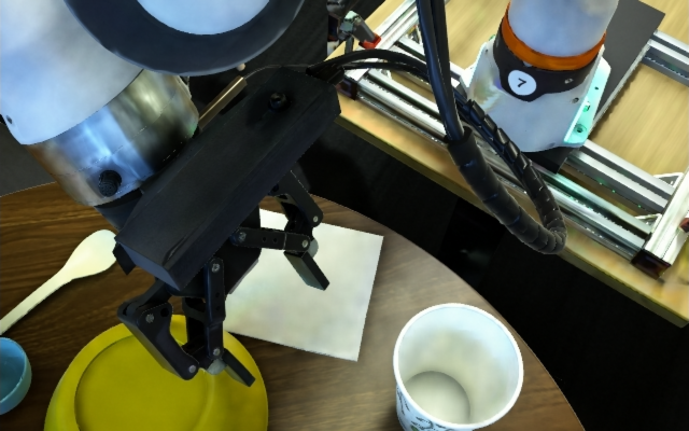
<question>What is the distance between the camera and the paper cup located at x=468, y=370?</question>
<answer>I'd say 22.0 in.</answer>
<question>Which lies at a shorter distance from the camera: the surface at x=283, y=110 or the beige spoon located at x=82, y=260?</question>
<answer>The surface at x=283, y=110 is nearer the lens.</answer>
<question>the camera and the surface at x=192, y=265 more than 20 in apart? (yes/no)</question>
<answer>No</answer>
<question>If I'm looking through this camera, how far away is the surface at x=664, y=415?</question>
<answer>It's 65.2 in away.</answer>
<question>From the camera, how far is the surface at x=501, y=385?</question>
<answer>It's roughly 20.1 in from the lens.</answer>
